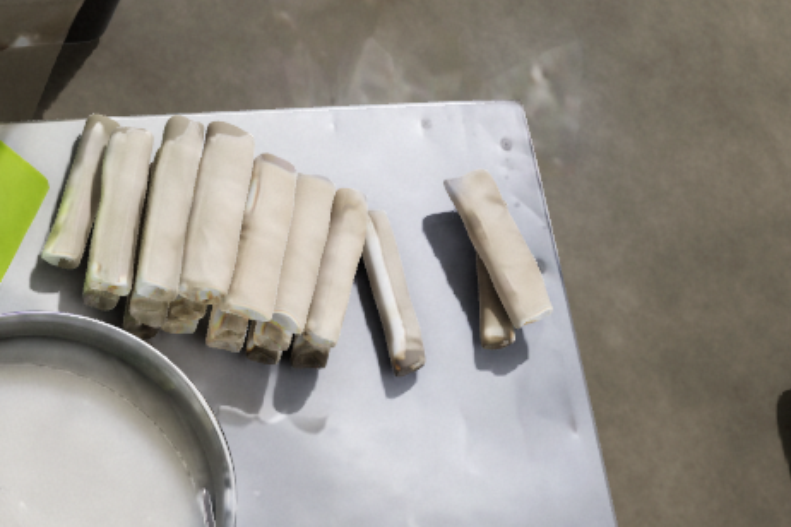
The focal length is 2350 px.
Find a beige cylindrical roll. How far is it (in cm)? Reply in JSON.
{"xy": [211, 257], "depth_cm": 129.3}
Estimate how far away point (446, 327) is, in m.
1.397
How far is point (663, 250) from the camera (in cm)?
221.0
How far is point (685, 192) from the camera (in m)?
2.242
